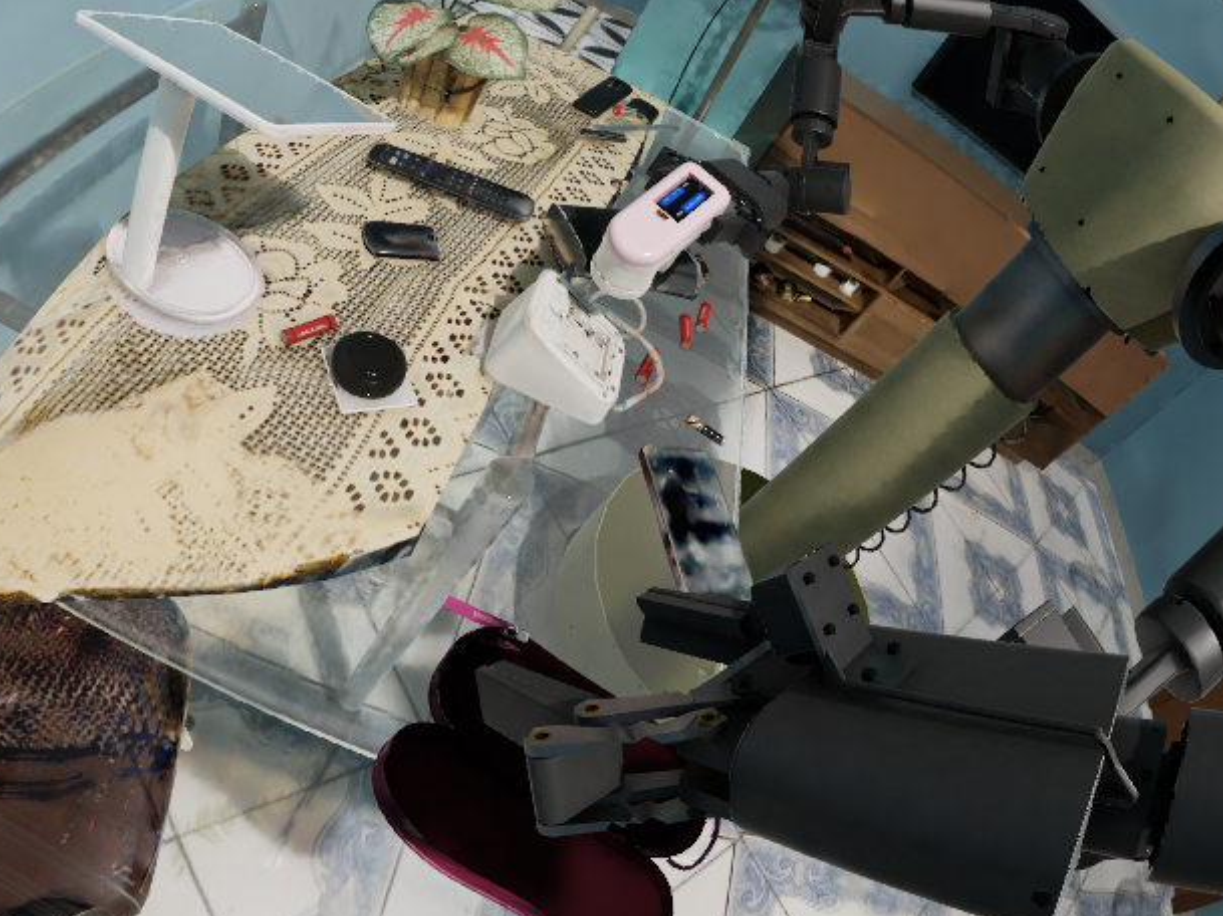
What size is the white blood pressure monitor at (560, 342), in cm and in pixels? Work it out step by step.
True span ~ 12.3 cm
Opposite edges: (500, 315), (622, 370)
Apparent span = sqrt((622 - 500)**2 + (370 - 315)**2) = 134 px
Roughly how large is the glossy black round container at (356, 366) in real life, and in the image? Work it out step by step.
True span ~ 6.2 cm
Opposite edges: (329, 365), (407, 365)
Apparent span = 407 - 329 = 78 px
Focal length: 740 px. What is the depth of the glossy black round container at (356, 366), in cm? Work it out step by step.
Distance from the camera = focal length * true span / apparent span = 740 * 6.2 / 78 = 58.8 cm
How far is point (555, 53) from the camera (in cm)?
117.5
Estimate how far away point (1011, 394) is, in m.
0.713
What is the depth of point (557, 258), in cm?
80.1
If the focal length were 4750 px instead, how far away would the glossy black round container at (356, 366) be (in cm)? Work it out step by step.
Distance from the camera = focal length * true span / apparent span = 4750 * 6.2 / 78 = 377.6 cm
